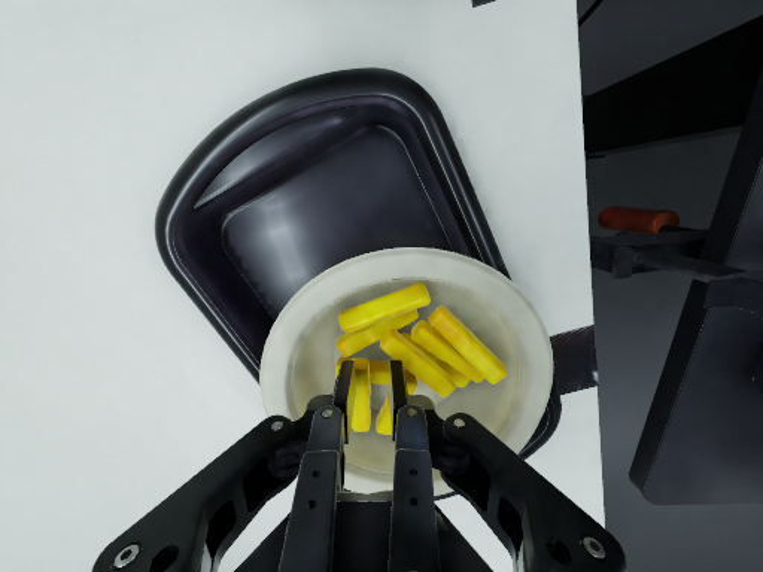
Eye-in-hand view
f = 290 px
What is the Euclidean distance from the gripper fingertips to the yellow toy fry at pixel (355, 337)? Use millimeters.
The gap is 24 mm.
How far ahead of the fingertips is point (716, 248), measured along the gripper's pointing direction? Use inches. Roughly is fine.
1 in more.
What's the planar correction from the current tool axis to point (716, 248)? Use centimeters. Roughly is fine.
Shift 20 cm right and 7 cm up.
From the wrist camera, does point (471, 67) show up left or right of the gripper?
For point (471, 67), it's right.
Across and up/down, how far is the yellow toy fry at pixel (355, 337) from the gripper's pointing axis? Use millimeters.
Shift 11 mm left and 15 mm up.
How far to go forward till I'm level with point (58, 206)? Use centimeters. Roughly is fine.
Approx. 3 cm.
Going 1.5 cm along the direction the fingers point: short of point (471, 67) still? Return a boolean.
true
